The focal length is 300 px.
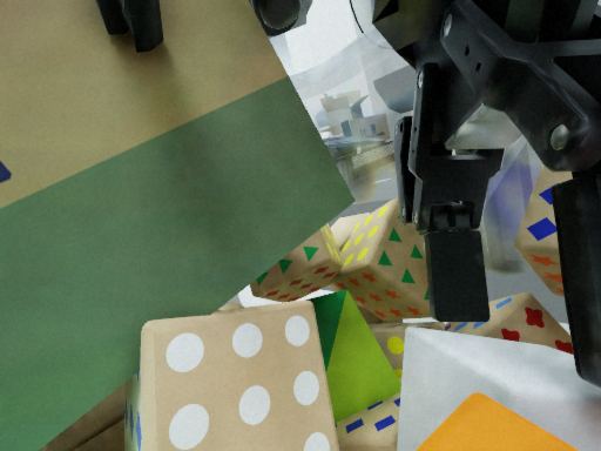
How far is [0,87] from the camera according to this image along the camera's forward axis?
0.212ft

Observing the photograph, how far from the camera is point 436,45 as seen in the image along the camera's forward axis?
0.114 meters

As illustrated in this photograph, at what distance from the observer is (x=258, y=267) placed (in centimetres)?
9.3

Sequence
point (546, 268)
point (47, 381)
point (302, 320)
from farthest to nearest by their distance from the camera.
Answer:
point (546, 268)
point (302, 320)
point (47, 381)

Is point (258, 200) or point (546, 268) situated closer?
point (258, 200)

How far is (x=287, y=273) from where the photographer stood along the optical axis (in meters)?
0.178

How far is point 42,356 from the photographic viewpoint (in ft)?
0.221

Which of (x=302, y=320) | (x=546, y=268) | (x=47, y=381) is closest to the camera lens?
(x=47, y=381)

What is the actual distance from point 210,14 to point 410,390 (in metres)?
0.135

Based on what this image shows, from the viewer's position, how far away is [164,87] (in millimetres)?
80

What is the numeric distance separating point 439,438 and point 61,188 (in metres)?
0.090

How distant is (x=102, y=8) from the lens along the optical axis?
66 millimetres

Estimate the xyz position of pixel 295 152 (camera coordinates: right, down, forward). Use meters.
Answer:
(-0.002, -0.025, 0.099)

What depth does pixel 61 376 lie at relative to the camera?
0.227ft

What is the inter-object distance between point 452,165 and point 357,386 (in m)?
0.114

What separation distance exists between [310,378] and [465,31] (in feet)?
0.360

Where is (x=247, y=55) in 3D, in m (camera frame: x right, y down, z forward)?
(-0.017, -0.053, 0.092)

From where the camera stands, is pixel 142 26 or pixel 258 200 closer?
pixel 142 26

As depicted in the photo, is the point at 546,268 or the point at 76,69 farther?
the point at 546,268

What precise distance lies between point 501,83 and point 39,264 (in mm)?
113

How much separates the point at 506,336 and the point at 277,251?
0.390 feet

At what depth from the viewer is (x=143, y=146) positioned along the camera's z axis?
78mm

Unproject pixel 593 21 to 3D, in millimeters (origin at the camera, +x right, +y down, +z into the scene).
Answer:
(73, -51, 74)
